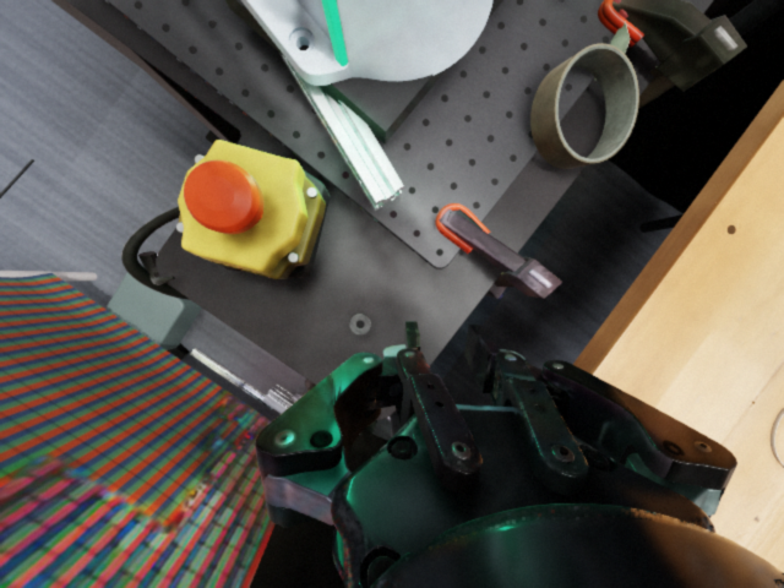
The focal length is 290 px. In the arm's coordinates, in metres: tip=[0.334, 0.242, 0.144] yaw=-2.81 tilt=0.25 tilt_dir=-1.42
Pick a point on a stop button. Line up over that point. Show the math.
Stop button: at (251, 233)
Where the gripper would land: (419, 319)
Error right in the picture ≈ -0.125 m
Error up in the picture ≈ 0.061 m
Picture right, in the arm's axes = (cos(yaw), sin(yaw)) = (cos(-2.81), sin(-2.81)) = (-0.946, -0.326)
Picture up, in the arm's axes = (-sin(yaw), cos(yaw)) = (0.326, -0.946)
Move = error right × picture right + error up × picture up = -0.125 × (-0.946, -0.326) + 0.061 × (0.326, -0.946) = (0.138, -0.017) m
New position = tip + move = (0.334, 0.242) + (0.138, -0.017) = (0.472, 0.225) m
Length of the move = √(0.138² + (-0.017)²) = 0.139 m
Lined up before moving (within 0.02 m)? 0.139 ≥ 0.02, so no
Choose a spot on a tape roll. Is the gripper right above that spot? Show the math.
Tape roll: at (609, 77)
Where the gripper would land: (419, 319)
Error right in the picture ≈ 0.144 m
Error up in the picture ≈ 0.210 m
Picture right, in the arm's axes = (cos(yaw), sin(yaw)) = (cos(-2.81), sin(-2.81)) = (-0.946, -0.326)
Picture up, in the arm's axes = (-sin(yaw), cos(yaw)) = (0.326, -0.946)
Move = error right × picture right + error up × picture up = 0.144 × (-0.946, -0.326) + 0.210 × (0.326, -0.946) = (-0.068, -0.246) m
New position = tip + move = (0.334, 0.242) + (-0.068, -0.246) = (0.266, -0.004) m
Length of the move = √((-0.068)² + (-0.246)²) = 0.255 m
Lined up (within 0.02 m)? 0.255 ≥ 0.02, so no
